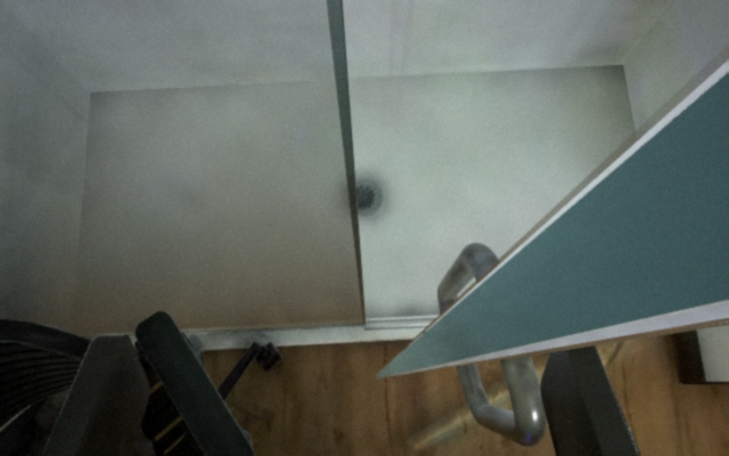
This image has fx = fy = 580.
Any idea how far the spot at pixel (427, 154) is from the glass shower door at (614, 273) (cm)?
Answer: Approx. 158.5 cm
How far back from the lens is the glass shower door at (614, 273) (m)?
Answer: Approx. 0.034 m
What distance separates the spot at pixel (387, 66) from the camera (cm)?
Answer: Approx. 160.9 cm
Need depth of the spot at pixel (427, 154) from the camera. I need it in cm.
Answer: Approx. 159.7 cm
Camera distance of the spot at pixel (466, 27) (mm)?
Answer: Approx. 1449 mm
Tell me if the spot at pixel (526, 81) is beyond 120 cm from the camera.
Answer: Yes
